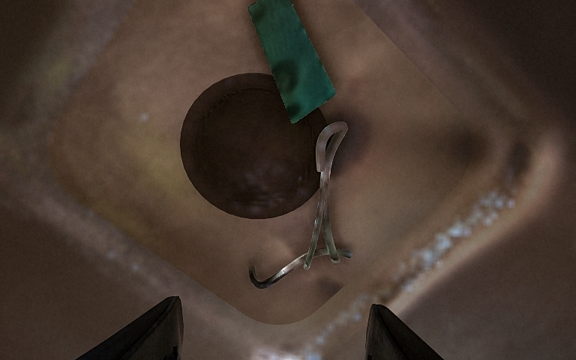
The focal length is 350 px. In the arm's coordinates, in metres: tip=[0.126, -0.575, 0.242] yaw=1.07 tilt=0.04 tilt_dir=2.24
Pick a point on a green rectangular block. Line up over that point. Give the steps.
Green rectangular block: pixel (301, 98)
Going straight down, the gripper lands at: (280, 150)
Offset right in the image ≈ 0.012 m
Offset up in the image ≈ 0.041 m
Image right, in the arm's axes = (cos(yaw), sin(yaw)) = (cos(1.07), sin(1.07)) = (0.480, 0.877)
Image up, in the arm's axes = (-sin(yaw), cos(yaw)) = (-0.877, 0.480)
Move = offset right × image right + offset up × image up = 0.012 × (0.480, 0.877) + 0.041 × (-0.877, 0.480) = (-0.030, 0.030) m
New position = tip + move = (0.126, -0.575) + (-0.030, 0.030) = (0.096, -0.545) m
Length of the move = √((-0.030)² + 0.030²) = 0.042 m
Lined up before the move (within 0.02 m)? 0.042 ≥ 0.02, so no
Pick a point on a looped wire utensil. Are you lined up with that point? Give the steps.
Looped wire utensil: pixel (328, 156)
Going straight down, the gripper lands at: (280, 150)
Offset right in the image ≈ 0.031 m
Offset up in the image ≈ 0.004 m
Image right, in the arm's axes = (cos(yaw), sin(yaw)) = (cos(1.07), sin(1.07)) = (0.480, 0.877)
Image up, in the arm's axes = (-sin(yaw), cos(yaw)) = (-0.877, 0.480)
Move = offset right × image right + offset up × image up = 0.031 × (0.480, 0.877) + 0.004 × (-0.877, 0.480) = (0.011, 0.029) m
New position = tip + move = (0.126, -0.575) + (0.011, 0.029) = (0.137, -0.546) m
Length of the move = √(0.011² + 0.029²) = 0.031 m
Lined up (within 0.02 m)? 0.031 ≥ 0.02, so no
